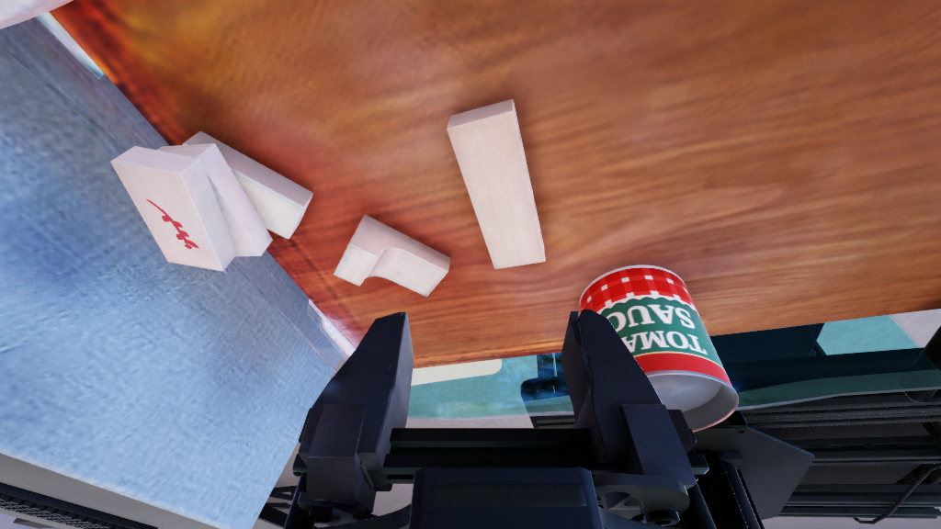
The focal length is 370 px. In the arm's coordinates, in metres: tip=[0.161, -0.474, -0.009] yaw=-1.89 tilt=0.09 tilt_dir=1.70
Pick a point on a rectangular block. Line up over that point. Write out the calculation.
Rectangular block: pixel (191, 203)
Where the gripper would land: (494, 194)
Offset right in the picture ≈ -0.136 m
Offset up in the picture ≈ 0.008 m (measured in the arm's xy plane; from this camera angle, the point appears below the landing spot)
Picture right, in the arm's axes = (cos(yaw), sin(yaw)) = (cos(-1.89), sin(-1.89)) = (-0.314, -0.949)
Picture up, in the arm's axes = (-sin(yaw), cos(yaw)) = (0.949, -0.314)
Move = offset right · picture right + offset up · picture up = -0.136 · (-0.314, -0.949) + 0.008 · (0.949, -0.314) = (0.050, 0.127) m
Goal = tip + move = (0.161, -0.474) + (0.050, 0.127) = (0.211, -0.347) m
Distance to move = √(0.050² + 0.127²) = 0.136 m
Lined up before moving (within 0.02 m)? 0.136 ≥ 0.02, so no
